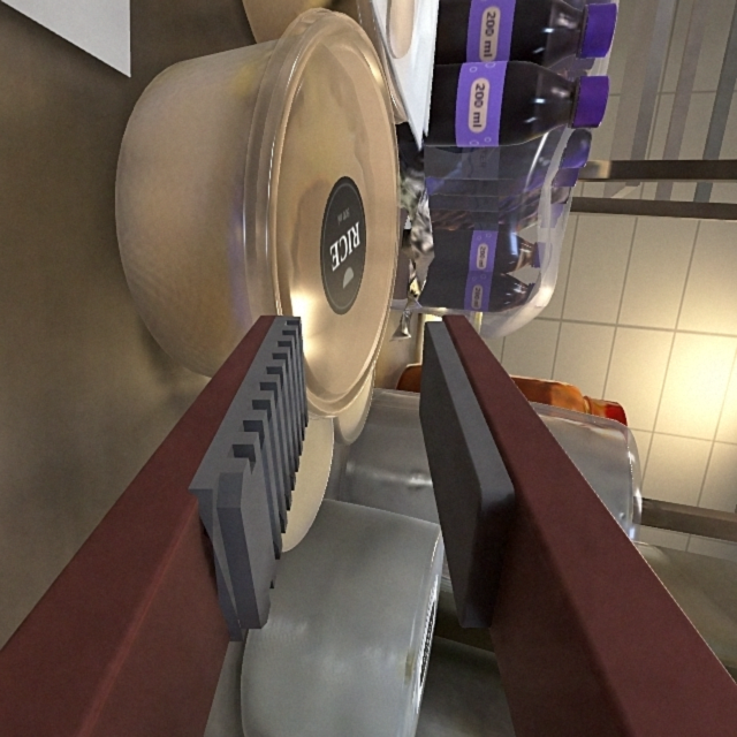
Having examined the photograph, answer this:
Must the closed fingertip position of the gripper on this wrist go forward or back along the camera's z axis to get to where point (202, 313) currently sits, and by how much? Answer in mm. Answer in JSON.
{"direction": "forward", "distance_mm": 64}

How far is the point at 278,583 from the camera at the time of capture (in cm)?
26.6

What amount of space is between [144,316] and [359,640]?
202mm

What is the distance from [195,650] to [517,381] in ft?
1.80

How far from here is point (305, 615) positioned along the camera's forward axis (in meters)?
0.26

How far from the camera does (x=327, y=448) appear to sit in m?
0.25

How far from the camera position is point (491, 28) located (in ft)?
0.96

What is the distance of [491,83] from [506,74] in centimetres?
1.0

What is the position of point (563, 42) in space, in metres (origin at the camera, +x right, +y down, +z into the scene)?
(0.127, -0.212, 0.294)

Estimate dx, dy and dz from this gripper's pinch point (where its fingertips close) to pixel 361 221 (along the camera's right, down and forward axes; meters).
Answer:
(-0.002, -0.059, 0.105)

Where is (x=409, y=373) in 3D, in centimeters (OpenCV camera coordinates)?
(5.2, 0.7, 57.4)

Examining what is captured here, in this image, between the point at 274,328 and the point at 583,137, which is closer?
the point at 274,328

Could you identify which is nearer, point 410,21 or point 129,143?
point 129,143

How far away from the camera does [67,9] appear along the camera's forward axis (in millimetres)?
115

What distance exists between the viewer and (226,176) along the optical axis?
0.403 ft

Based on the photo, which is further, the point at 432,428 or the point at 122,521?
the point at 432,428

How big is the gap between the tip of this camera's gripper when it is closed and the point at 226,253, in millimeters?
71

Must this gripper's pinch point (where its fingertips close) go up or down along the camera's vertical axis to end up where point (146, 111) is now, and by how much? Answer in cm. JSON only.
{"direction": "up", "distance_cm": 7.9}

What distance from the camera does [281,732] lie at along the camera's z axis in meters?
0.25

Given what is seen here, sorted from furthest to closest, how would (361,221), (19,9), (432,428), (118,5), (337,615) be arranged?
1. (337,615)
2. (361,221)
3. (118,5)
4. (19,9)
5. (432,428)

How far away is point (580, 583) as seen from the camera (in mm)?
29

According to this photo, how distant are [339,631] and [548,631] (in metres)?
0.25

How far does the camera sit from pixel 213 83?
13.3cm

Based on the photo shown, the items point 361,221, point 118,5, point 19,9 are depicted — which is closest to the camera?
point 19,9

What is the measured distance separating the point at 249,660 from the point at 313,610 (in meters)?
0.04

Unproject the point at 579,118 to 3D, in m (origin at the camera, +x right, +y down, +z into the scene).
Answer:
(0.133, -0.157, 0.284)
